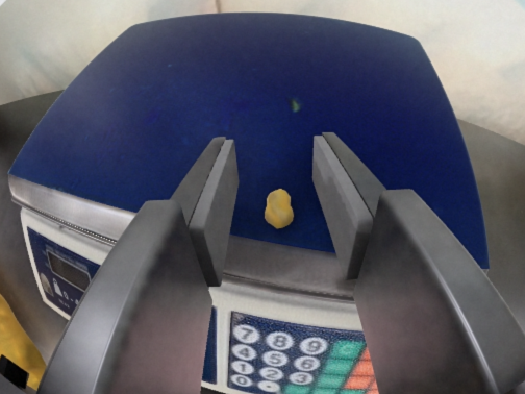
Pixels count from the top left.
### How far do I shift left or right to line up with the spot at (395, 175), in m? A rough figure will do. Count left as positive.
-0.05

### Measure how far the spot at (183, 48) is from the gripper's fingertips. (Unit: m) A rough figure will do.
0.15

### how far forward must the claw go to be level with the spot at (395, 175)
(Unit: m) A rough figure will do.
0.01

